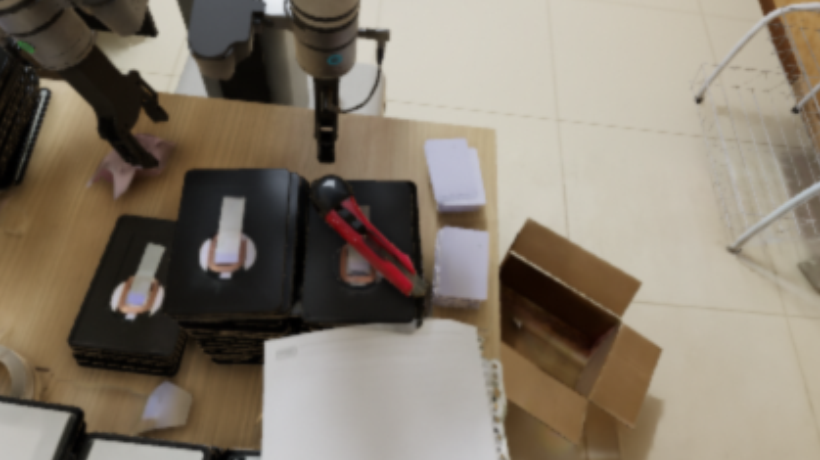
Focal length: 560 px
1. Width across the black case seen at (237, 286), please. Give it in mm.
101 millimeters
